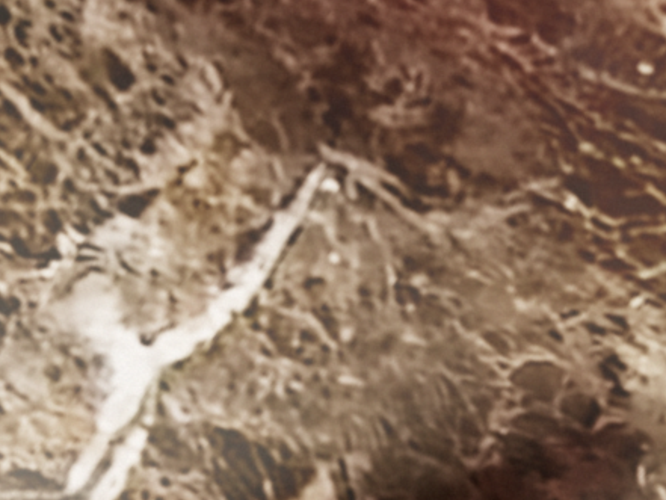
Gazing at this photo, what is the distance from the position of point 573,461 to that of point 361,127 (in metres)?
0.071

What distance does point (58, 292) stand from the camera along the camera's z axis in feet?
0.665

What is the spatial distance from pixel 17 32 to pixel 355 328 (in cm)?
7.7

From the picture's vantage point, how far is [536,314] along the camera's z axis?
21.5 centimetres

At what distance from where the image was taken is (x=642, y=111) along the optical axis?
0.213 metres

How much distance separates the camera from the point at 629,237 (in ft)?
0.706

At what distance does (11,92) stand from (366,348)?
75 mm

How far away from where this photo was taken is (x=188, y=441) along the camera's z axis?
8.21 inches

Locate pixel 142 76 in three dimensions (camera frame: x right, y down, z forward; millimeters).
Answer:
(-32, -29, 200)

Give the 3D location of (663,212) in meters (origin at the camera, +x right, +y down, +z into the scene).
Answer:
(0.059, -0.007, 0.216)

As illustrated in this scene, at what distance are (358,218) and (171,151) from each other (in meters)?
0.034

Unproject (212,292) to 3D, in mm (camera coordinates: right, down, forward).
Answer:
(-21, 7, 206)

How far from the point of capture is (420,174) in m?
0.209

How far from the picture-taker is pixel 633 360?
218 mm

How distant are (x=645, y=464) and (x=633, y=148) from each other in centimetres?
5.7

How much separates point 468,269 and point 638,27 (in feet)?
0.170

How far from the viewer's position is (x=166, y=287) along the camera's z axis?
0.205 metres

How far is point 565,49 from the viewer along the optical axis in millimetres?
210
